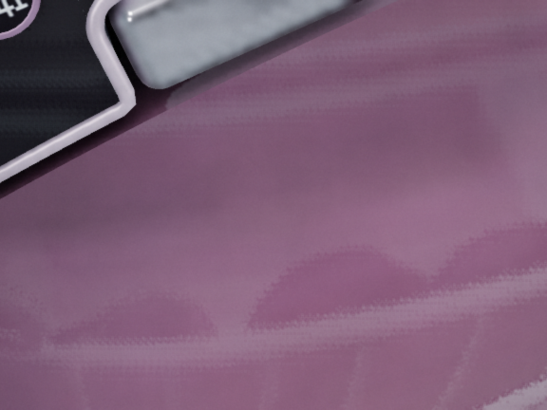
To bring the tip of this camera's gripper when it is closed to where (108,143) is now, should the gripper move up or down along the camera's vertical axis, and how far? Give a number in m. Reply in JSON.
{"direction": "up", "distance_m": 0.024}

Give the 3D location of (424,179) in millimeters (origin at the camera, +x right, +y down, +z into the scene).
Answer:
(29, -5, 168)

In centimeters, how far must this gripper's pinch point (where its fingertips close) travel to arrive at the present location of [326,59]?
5.8

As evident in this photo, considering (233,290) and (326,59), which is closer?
(326,59)

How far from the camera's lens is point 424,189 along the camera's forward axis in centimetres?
17.0

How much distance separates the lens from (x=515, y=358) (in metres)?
0.224

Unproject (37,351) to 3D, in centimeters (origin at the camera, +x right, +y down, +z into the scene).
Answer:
(-4.8, 3.0, 17.4)

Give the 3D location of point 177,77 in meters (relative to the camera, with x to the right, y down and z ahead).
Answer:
(-0.016, -0.021, 0.139)

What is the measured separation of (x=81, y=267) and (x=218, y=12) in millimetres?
56

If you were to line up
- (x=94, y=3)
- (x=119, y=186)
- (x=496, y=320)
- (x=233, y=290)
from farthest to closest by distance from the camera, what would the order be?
(x=496, y=320), (x=233, y=290), (x=119, y=186), (x=94, y=3)

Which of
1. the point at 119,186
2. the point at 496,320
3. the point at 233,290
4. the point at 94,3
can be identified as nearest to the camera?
the point at 94,3

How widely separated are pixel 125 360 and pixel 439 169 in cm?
7.6

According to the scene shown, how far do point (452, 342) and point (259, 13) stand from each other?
10.6 centimetres

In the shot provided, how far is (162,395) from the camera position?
0.191 metres

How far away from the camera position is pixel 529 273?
0.199 m

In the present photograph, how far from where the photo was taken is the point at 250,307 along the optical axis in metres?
0.178

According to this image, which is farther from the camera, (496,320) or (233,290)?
(496,320)

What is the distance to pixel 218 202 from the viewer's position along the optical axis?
157 mm

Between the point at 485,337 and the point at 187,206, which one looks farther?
the point at 485,337

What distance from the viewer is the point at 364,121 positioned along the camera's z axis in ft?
0.507

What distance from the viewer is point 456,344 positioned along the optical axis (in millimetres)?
210

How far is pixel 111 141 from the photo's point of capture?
145 mm

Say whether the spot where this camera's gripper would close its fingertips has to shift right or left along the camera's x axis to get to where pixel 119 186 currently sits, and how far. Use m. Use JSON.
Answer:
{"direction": "left", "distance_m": 0.035}

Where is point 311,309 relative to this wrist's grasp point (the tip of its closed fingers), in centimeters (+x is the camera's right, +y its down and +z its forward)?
(0.0, 0.9, 8.4)

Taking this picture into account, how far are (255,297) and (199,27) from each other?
0.063 meters

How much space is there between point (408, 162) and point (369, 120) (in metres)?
0.014
